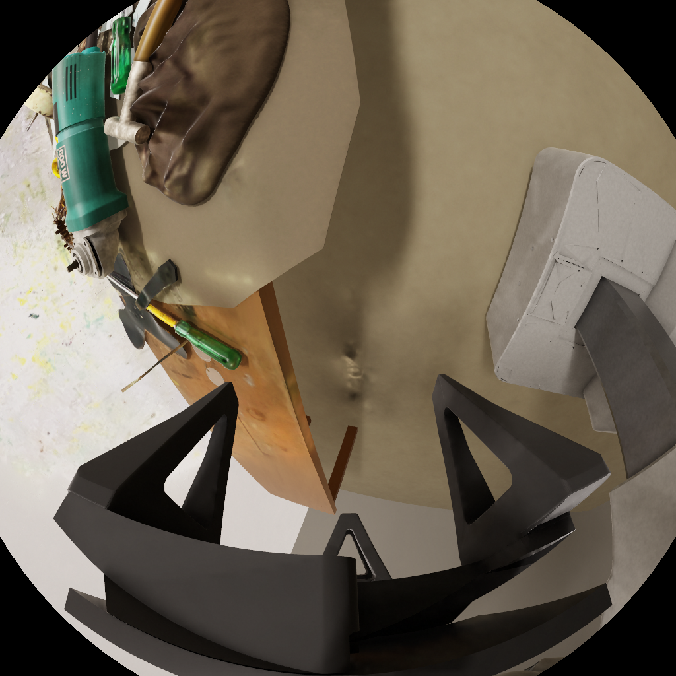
farther of the hammer located at (127, 119) and the dark metal bracket located at (164, 272): The dark metal bracket.
farther of the teal angle grinder located at (78, 177) and the brown cloth located at (183, 100): The teal angle grinder.
farther of the spot at (337, 166) and the green screwdriver located at (230, 358): The green screwdriver located at (230, 358).
farther of the spot at (557, 202) and the spot at (498, 524): The spot at (557, 202).
farther of the spot at (314, 222) and the spot at (464, 605): The spot at (314, 222).
farther of the spot at (520, 488) and the spot at (468, 395): The spot at (468, 395).
measured distance the green screwdriver located at (230, 358) to the dark metal bracket located at (164, 272): 14.6 centimetres.
